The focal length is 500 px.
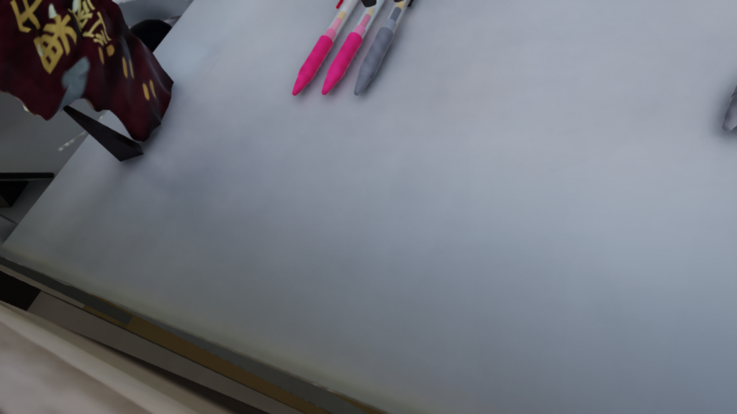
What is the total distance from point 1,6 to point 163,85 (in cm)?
14.3

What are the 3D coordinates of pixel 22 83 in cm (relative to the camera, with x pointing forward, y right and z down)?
(35.5, -24.6, -8.8)

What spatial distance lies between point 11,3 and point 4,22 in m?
0.019

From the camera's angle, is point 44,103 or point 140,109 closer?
point 44,103

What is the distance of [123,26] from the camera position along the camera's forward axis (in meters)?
0.444

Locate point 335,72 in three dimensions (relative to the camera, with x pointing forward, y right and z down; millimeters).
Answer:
(361, -24, -98)

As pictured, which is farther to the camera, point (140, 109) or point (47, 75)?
point (140, 109)

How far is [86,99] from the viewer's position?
1.345 feet

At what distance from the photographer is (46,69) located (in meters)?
0.371

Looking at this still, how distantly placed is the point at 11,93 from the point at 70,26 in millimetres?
72

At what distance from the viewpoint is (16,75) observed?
351 millimetres

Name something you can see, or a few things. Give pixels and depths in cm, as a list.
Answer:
- grey pen grip (364, 75): 34.4 cm
- pink pen grip (337, 63): 36.4 cm

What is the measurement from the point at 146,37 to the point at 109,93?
335mm

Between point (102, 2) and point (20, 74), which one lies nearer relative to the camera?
point (20, 74)

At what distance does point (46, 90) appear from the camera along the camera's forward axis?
366mm

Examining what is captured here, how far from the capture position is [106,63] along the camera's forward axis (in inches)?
16.17

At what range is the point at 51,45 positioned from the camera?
0.378 metres

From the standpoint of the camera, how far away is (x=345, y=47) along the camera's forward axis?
37.1 centimetres
